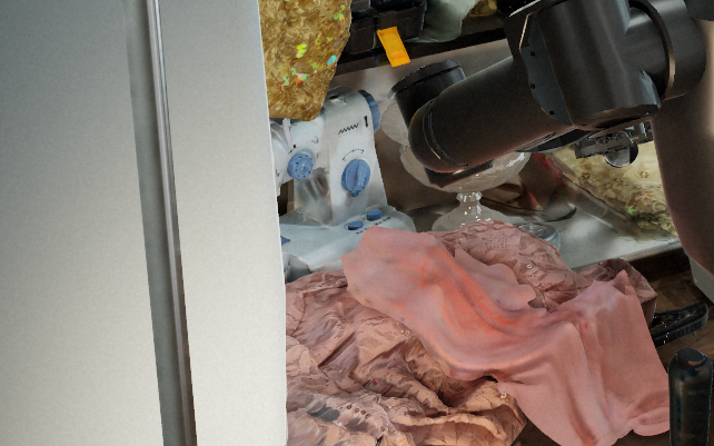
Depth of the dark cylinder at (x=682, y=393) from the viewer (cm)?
283 centimeters

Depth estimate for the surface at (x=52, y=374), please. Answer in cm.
225 centimeters

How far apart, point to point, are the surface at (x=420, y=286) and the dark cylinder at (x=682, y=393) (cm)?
33 centimeters

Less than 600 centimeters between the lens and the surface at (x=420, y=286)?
yes

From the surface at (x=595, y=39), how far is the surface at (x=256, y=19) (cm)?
36 centimeters

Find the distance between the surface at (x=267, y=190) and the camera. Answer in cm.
231 centimeters

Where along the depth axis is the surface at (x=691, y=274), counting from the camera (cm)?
325 centimeters

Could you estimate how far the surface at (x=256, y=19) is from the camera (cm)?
224 centimeters

